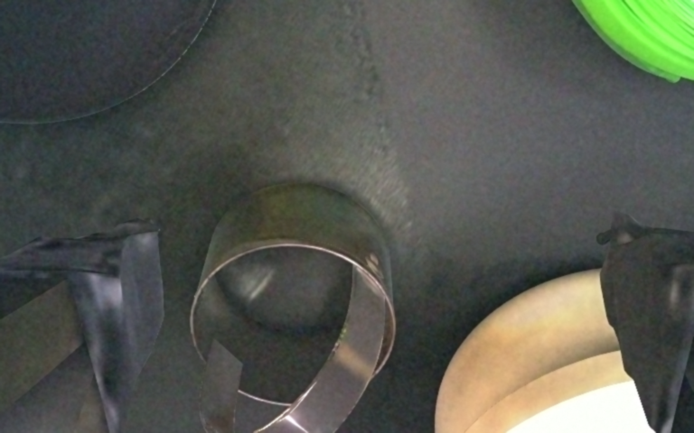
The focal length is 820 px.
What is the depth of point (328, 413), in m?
0.18
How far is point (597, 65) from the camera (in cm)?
21.0
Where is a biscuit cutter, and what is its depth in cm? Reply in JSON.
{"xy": [341, 353], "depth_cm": 18.0}
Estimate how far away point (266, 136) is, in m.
0.22
